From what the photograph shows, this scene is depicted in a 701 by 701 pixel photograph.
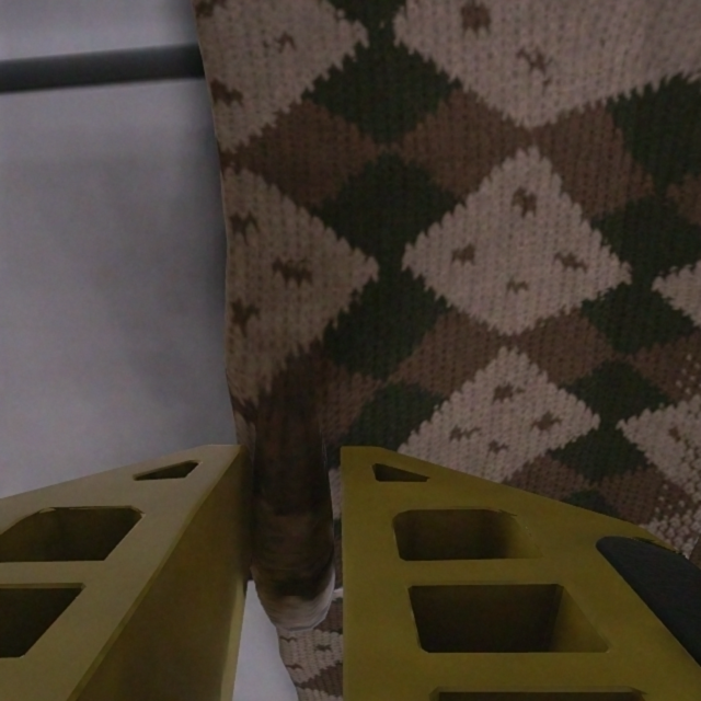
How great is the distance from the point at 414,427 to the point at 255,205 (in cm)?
4.0

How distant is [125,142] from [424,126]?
42 mm

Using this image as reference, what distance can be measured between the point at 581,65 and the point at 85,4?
0.206ft

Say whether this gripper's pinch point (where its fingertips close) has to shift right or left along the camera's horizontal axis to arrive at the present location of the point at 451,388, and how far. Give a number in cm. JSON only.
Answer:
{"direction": "right", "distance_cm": 2.3}

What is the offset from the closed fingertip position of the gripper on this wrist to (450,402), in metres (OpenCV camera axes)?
(0.023, -0.009, 0.013)

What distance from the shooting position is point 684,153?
80 millimetres

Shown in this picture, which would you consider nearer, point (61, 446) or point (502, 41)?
point (502, 41)

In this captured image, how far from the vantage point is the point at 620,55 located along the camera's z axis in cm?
7.5

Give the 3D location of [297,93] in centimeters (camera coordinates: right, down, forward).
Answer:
(-0.6, -3.1, 7.3)

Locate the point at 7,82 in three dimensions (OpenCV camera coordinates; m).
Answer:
(-0.046, -0.036, 0.081)

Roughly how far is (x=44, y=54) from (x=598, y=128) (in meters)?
0.073

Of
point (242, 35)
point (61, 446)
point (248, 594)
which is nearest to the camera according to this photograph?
point (242, 35)

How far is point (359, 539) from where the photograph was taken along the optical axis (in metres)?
0.048

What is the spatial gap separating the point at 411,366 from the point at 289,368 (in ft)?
0.060

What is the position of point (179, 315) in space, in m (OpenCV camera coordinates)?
(-0.028, -0.006, 0.099)

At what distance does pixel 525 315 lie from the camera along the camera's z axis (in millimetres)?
89

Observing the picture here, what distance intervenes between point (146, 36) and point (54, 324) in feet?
0.157

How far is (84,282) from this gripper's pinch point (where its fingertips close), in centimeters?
4.7

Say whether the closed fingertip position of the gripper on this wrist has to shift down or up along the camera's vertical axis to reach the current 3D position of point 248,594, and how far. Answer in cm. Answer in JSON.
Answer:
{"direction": "down", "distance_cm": 3.7}

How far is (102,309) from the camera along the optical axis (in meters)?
0.098

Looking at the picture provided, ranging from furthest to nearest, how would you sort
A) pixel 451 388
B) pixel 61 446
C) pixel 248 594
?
pixel 248 594
pixel 61 446
pixel 451 388

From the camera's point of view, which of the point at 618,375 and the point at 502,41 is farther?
the point at 618,375

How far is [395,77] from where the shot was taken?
7.3 cm

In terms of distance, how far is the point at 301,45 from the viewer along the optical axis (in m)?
0.071

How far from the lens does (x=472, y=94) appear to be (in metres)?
0.075

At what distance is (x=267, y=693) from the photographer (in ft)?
0.501
